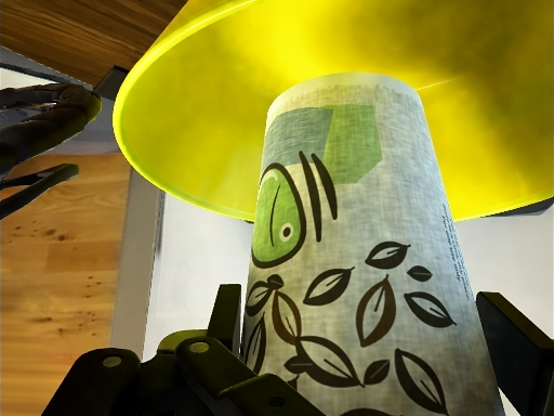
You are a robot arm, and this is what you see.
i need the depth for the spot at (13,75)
approximately 4.0 feet
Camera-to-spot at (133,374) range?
approximately 0.3 feet
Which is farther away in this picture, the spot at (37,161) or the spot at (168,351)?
the spot at (37,161)
